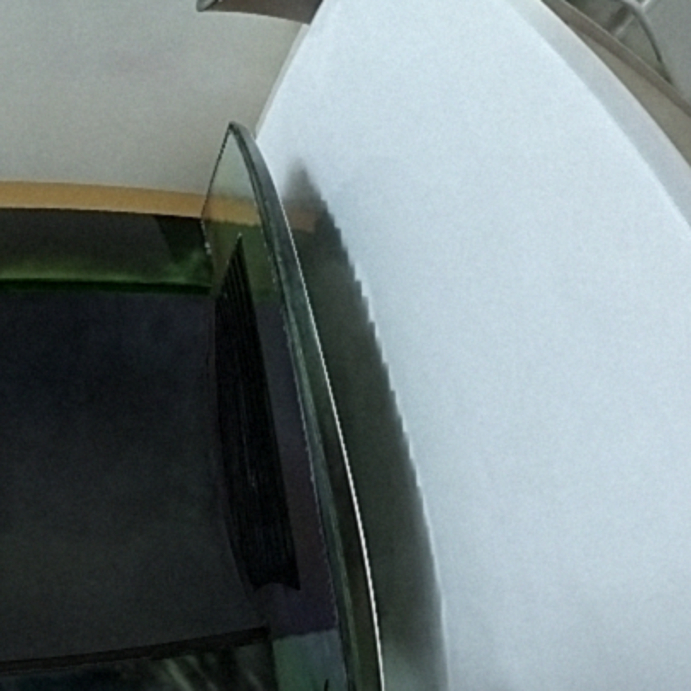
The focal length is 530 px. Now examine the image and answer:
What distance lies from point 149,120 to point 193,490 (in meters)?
0.747

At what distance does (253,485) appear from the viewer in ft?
0.552

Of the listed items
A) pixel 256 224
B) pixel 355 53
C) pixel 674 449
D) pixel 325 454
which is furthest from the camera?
pixel 355 53

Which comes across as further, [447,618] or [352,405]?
[352,405]

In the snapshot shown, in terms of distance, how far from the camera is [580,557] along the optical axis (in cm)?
10.0

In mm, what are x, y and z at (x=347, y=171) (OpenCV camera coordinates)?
(0, -73, 215)

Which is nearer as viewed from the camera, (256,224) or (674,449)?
(674,449)

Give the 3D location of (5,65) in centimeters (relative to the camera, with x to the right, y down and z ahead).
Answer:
(-49.2, -42.6, 59.7)

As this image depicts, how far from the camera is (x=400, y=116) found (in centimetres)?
18.1

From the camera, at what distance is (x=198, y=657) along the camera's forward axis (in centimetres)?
14.3

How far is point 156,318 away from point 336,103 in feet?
0.416

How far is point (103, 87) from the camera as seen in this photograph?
2.263 ft

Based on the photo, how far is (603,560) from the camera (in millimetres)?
95

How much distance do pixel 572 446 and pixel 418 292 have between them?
0.074m

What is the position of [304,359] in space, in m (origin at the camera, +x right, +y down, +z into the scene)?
(-0.011, 0.003, 0.138)

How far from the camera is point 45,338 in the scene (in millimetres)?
200

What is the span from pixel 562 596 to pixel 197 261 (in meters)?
0.203

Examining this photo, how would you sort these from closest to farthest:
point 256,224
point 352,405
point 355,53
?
1. point 256,224
2. point 352,405
3. point 355,53

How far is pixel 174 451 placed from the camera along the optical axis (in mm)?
212

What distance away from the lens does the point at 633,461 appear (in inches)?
3.63

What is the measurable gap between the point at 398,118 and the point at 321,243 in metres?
0.070

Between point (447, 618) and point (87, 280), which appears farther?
point (87, 280)
